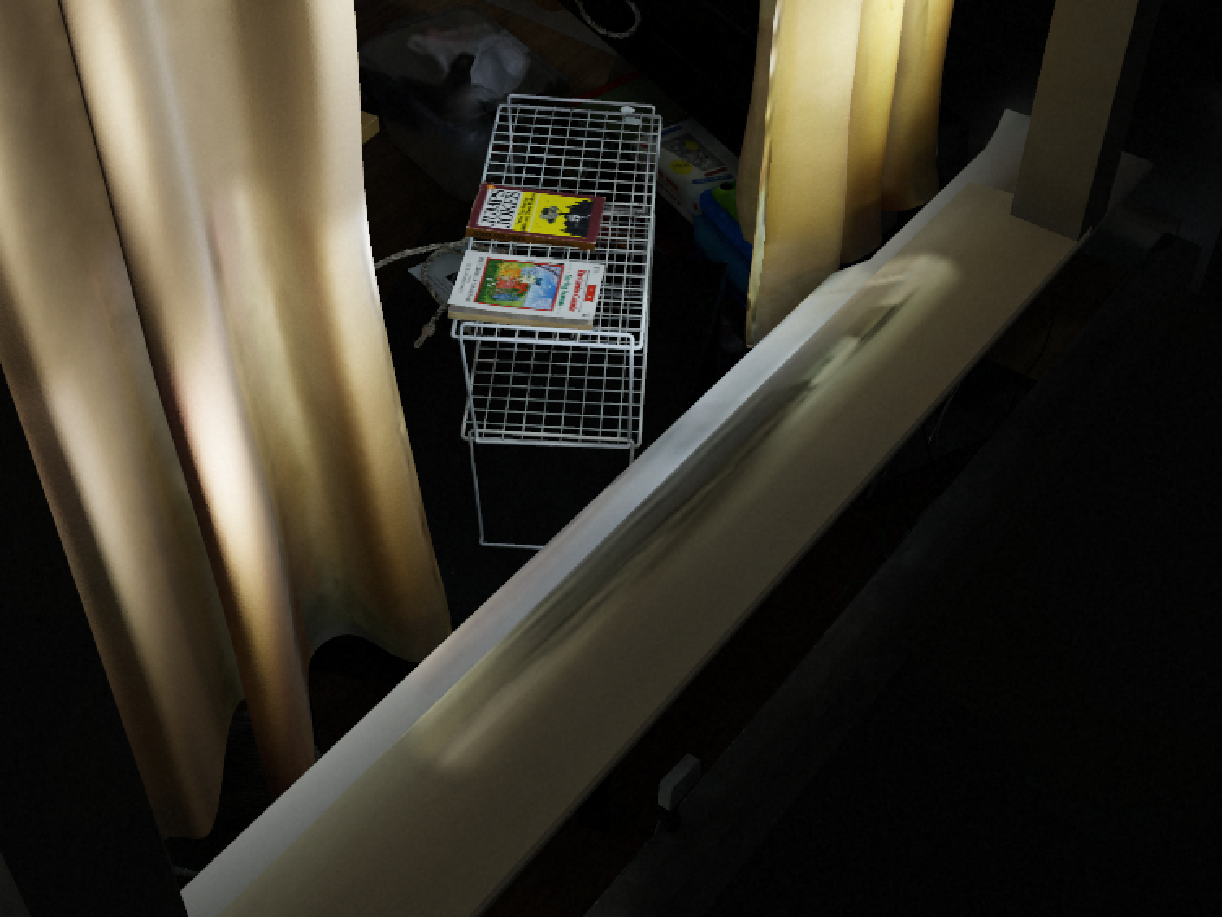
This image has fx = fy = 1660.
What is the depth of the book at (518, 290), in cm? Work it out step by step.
Actual size ~ 19.2 cm
Edge pixels: (455, 283), (597, 299)
Size in pixels = sqrt((597 - 455)**2 + (299 - 283)**2) = 143 px
Depth = focal length * actual size / size in pixels = 1660 * 19.2 / 143 = 222.9 cm
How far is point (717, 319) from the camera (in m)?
2.931
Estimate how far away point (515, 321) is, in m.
2.181
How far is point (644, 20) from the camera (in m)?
3.295
